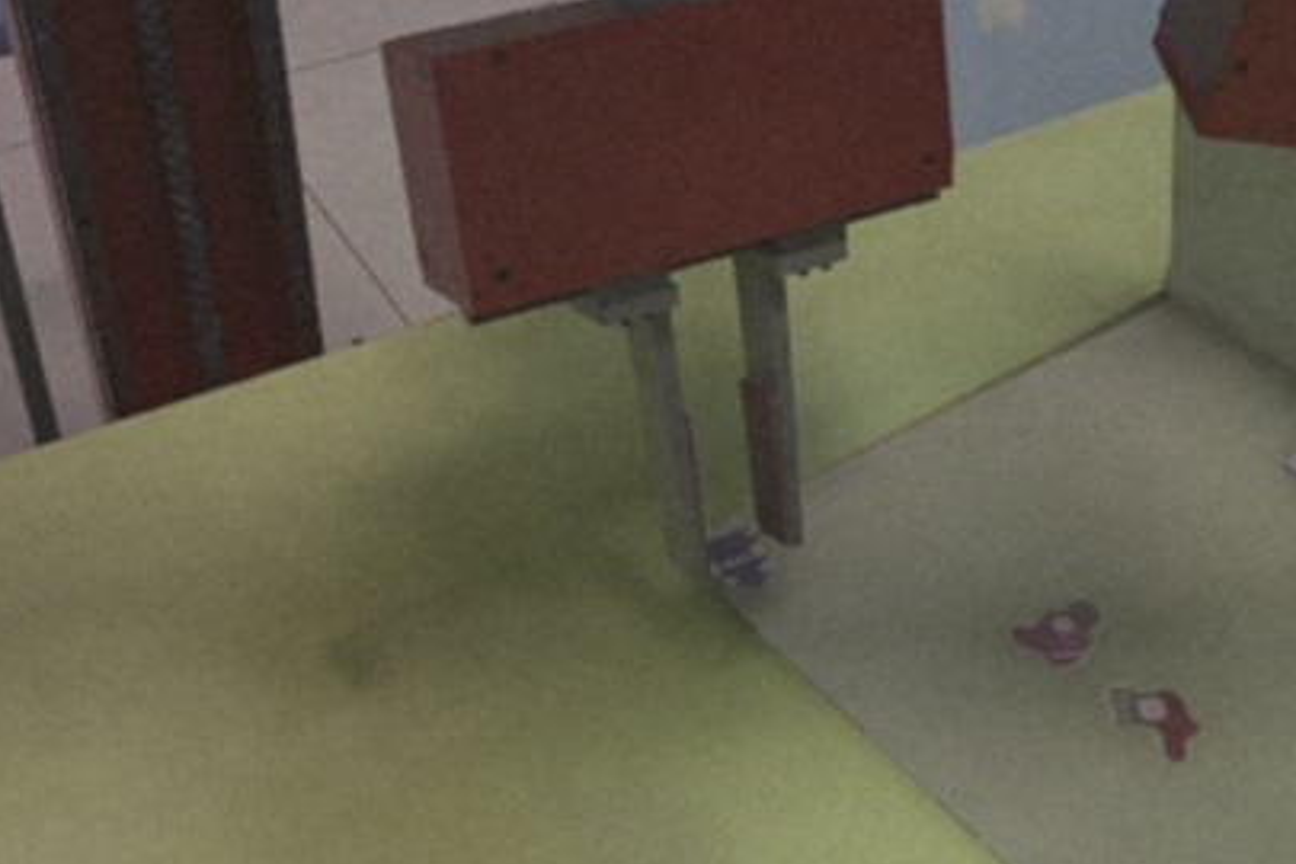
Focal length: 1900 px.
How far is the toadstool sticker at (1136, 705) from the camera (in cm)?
59.5
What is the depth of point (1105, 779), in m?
0.58
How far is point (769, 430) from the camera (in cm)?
60.0
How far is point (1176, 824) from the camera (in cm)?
56.9
